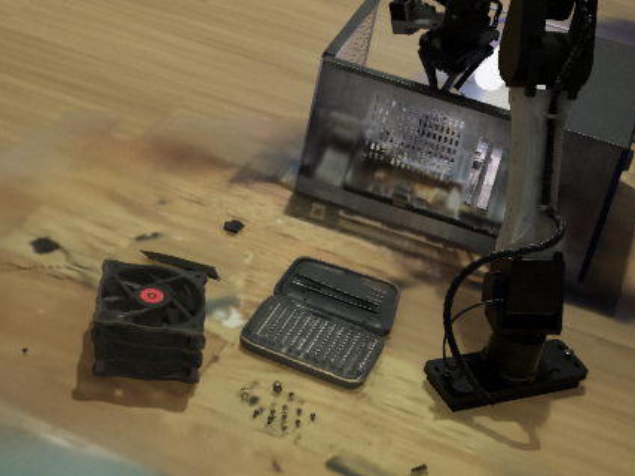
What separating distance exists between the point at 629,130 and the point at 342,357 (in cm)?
50.3

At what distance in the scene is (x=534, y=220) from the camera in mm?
1598

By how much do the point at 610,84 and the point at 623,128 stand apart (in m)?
0.130

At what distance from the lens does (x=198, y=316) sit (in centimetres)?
155.1

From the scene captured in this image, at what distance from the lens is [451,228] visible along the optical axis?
1.925m

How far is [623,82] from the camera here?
6.400 ft

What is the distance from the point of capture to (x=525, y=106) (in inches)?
62.34

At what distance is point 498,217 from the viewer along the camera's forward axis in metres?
1.895

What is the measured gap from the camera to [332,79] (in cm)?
187.0

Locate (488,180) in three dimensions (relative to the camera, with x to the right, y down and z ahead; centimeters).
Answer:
(24.4, -8.2, 201.3)

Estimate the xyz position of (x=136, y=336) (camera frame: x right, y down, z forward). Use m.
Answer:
(-0.197, 0.107, 1.526)

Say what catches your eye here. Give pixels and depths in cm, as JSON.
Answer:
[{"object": "black tool kit case", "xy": [299, 313], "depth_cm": 170.3}, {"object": "black fan", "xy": [174, 295], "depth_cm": 161.1}]

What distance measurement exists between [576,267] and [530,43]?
428 millimetres

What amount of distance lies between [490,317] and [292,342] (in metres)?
0.232

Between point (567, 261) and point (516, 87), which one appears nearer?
point (516, 87)

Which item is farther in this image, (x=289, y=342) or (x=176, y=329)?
(x=289, y=342)

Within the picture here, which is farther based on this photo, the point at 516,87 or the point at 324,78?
the point at 324,78

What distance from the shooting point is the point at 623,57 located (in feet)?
6.641
